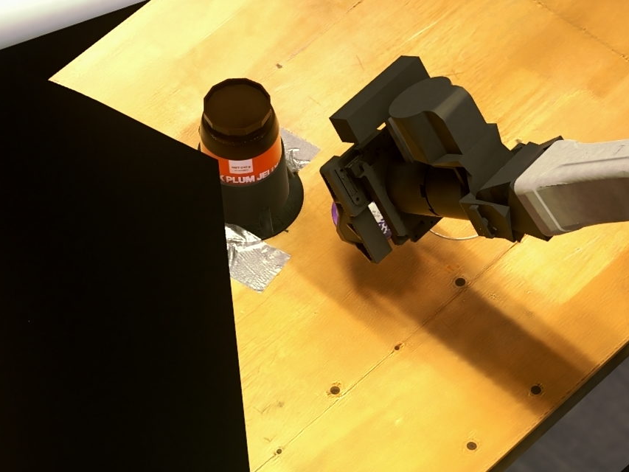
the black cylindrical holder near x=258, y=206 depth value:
8.6 ft
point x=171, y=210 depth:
3.9 ft
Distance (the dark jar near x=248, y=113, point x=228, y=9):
0.9 ft
